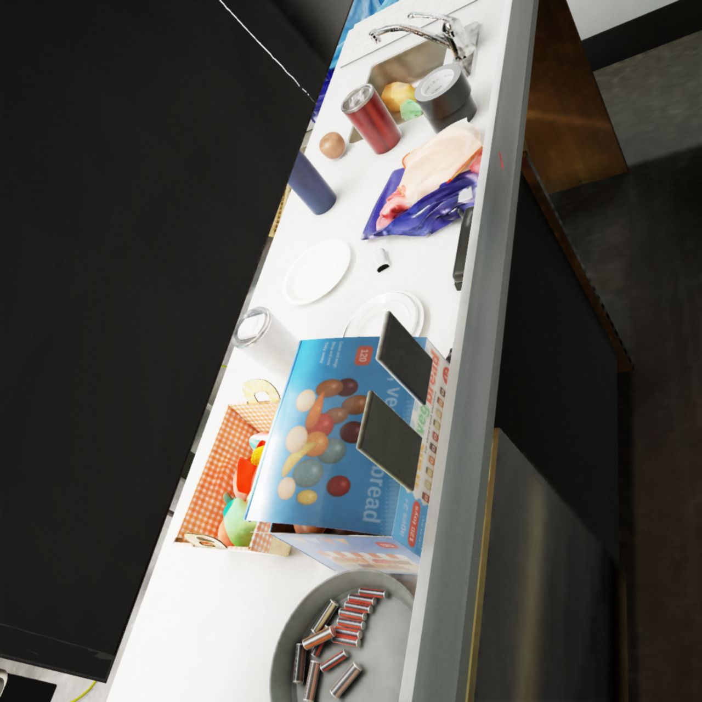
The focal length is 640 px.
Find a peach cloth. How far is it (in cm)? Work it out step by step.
Position in the image: (437, 170)
Opposite edges: (397, 188), (479, 133)
Apparent span = √((479 − 397)² + (188 − 133)²) = 99 px
True span ≈ 19.0 cm
Distance from the camera = focal length × true span / apparent span = 640 × 19.0 / 99 = 122.8 cm
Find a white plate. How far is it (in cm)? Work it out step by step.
Position in the image: (328, 270)
Opposite edges: (286, 301), (345, 242)
Apparent span = √((345 − 286)² + (301 − 242)²) = 83 px
True span ≈ 18.0 cm
Distance from the camera = focal length × true span / apparent span = 640 × 18.0 / 83 = 138.8 cm
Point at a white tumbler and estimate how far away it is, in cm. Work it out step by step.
Position in the image: (273, 358)
Opposite edges: (259, 364), (289, 331)
Apparent span = √((289 − 259)² + (364 − 331)²) = 45 px
True span ≈ 8.1 cm
Distance from the camera = focal length × true span / apparent span = 640 × 8.1 / 45 = 115.2 cm
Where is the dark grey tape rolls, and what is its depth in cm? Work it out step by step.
Position in the image: (446, 94)
Opposite edges: (419, 105), (466, 77)
Apparent span = √((466 − 419)² + (105 − 77)²) = 55 px
True span ≈ 11.1 cm
Distance from the camera = focal length × true span / apparent span = 640 × 11.1 / 55 = 129.2 cm
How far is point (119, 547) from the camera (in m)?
0.424
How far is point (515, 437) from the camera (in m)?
1.065
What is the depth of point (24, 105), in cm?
41.5
